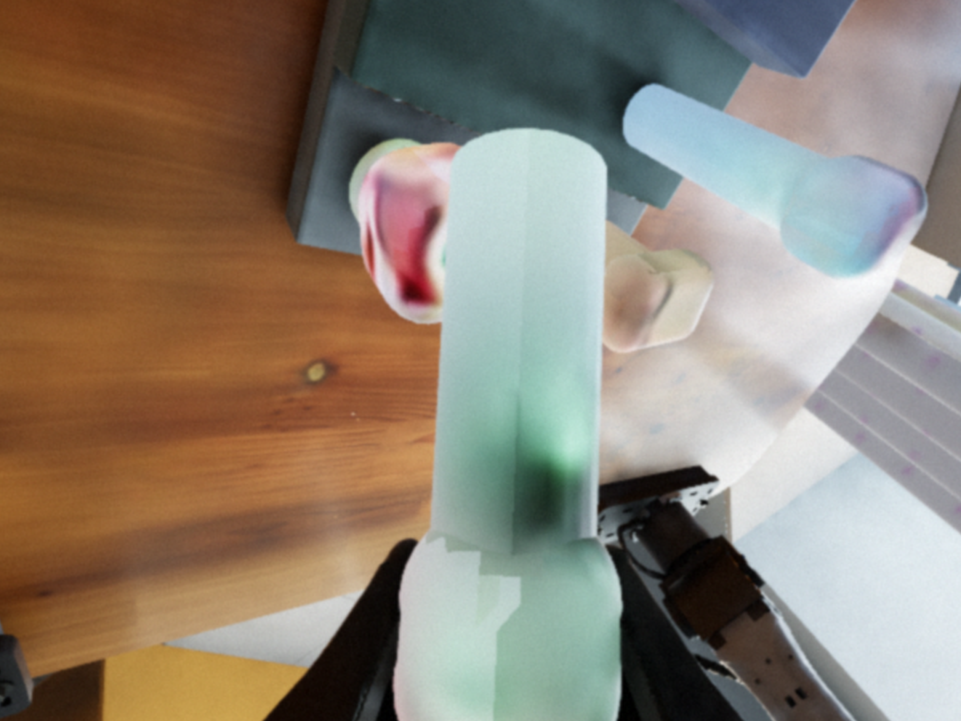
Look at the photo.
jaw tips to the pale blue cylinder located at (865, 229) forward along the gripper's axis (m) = 0.071
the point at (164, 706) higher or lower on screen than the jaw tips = lower
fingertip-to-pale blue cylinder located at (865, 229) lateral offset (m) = 0.092 to the right
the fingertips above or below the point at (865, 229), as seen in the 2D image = below
